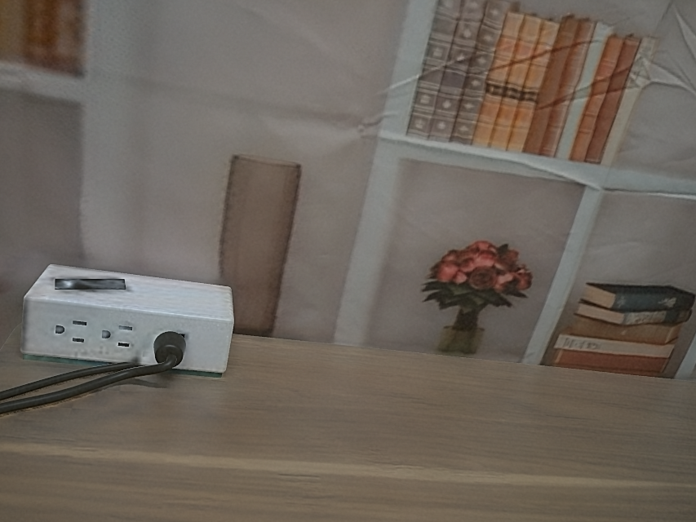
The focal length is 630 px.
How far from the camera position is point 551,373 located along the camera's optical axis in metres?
0.597

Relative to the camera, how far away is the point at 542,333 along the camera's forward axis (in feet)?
1.956

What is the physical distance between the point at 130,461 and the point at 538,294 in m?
0.377

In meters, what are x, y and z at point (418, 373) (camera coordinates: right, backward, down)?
(0.059, -0.534, 0.096)

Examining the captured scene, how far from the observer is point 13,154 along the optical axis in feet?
1.429

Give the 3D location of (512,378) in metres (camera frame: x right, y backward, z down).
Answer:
(0.146, -0.566, 0.105)

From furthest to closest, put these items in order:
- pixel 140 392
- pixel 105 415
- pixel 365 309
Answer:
pixel 365 309, pixel 140 392, pixel 105 415

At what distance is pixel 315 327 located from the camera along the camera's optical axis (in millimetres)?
543

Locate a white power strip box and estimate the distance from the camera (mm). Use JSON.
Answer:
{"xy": [136, 316], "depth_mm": 429}

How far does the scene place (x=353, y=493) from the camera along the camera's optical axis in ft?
1.205

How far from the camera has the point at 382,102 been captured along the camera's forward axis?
469mm

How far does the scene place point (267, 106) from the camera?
44.7 centimetres

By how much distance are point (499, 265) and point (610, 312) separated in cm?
13.0

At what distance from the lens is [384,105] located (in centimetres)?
47.0

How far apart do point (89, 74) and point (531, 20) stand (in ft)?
1.047

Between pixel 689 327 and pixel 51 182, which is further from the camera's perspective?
pixel 689 327

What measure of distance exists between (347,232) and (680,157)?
296 mm

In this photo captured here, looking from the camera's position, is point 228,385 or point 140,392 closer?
point 140,392
